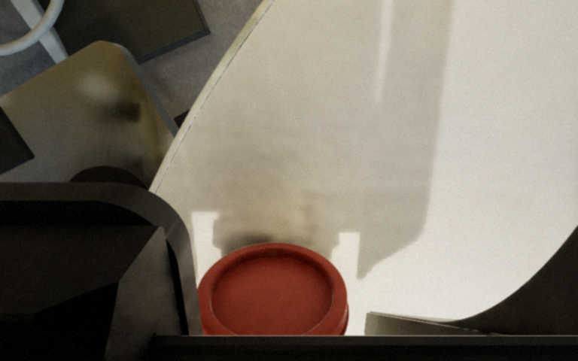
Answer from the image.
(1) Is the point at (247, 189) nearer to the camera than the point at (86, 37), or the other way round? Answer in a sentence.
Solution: The point at (247, 189) is in front.
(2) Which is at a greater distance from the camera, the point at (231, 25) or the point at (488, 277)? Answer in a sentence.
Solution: It would be the point at (231, 25).
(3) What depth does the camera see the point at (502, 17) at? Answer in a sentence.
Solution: I'd say 4.9 inches.
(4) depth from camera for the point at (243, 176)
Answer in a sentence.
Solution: Its depth is about 5.5 inches.
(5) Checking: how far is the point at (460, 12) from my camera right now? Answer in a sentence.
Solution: I'd estimate 4.9 inches.
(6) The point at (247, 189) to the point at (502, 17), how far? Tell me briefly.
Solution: Around 4.8 inches.
